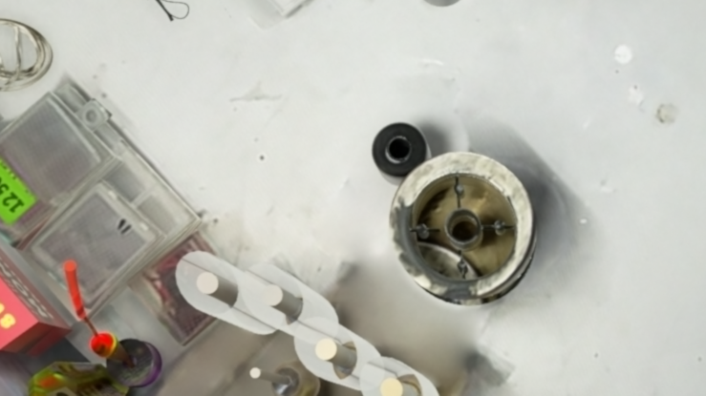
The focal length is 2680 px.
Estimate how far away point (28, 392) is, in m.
1.389
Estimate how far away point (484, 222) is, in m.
1.438
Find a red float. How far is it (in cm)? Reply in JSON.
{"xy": [109, 342], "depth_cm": 136.3}
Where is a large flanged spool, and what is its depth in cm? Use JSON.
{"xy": [476, 250], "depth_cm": 143.5}
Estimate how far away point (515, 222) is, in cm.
139.2
